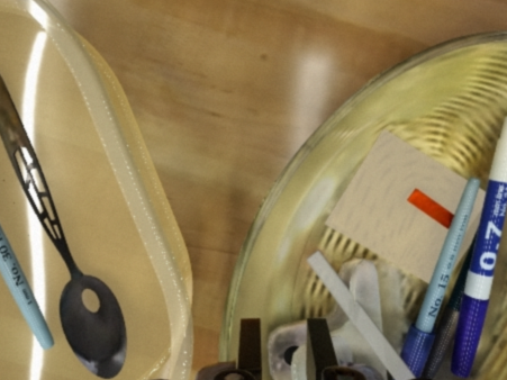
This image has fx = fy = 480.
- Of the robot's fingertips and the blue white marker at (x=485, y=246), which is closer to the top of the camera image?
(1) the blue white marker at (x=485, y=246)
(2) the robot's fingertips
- 1
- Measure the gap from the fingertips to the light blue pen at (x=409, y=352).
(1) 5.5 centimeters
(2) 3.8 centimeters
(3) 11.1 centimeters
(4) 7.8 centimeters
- 3
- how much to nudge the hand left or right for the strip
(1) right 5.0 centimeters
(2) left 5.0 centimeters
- 1
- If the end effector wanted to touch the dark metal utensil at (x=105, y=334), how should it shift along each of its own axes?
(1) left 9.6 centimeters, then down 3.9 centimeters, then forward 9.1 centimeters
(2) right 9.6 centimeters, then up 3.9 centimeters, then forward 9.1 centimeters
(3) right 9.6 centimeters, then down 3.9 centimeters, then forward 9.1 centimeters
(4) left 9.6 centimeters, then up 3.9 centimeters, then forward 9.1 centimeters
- 1
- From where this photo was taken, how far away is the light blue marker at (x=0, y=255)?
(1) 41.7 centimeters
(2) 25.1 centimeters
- 2
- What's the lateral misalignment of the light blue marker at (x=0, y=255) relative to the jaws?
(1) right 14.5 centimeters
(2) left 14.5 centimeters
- 2
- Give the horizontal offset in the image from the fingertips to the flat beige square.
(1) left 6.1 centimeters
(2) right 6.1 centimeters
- 2
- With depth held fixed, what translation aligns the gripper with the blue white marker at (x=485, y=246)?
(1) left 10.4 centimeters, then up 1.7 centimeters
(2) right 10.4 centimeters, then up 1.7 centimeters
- 2
